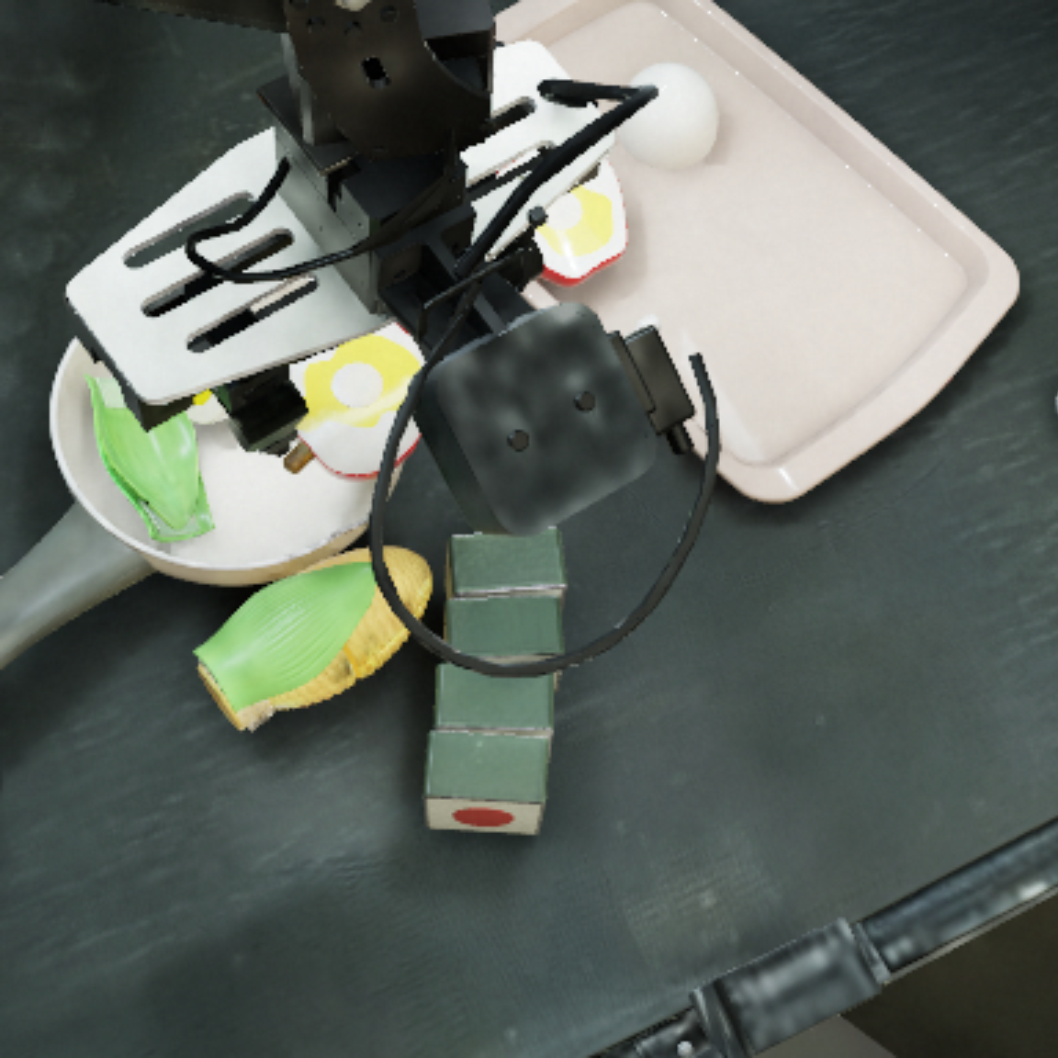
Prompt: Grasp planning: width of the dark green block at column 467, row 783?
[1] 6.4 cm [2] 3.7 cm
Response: [2]

